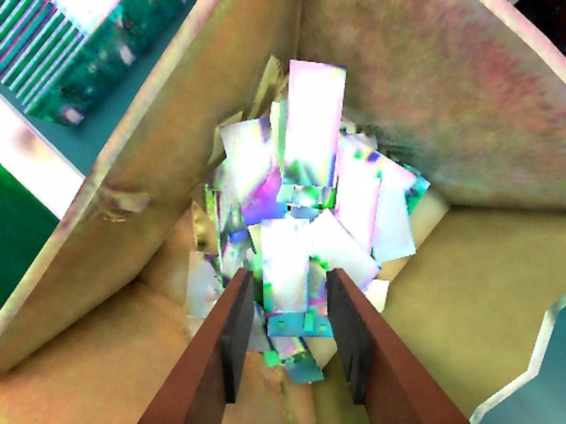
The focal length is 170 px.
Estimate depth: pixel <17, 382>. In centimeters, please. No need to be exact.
7cm
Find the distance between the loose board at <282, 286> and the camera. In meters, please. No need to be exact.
0.10m
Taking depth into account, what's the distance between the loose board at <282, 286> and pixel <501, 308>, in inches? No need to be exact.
4in
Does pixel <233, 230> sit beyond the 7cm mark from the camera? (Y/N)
Y
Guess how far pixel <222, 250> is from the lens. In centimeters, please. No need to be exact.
10cm
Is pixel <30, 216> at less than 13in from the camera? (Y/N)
Y
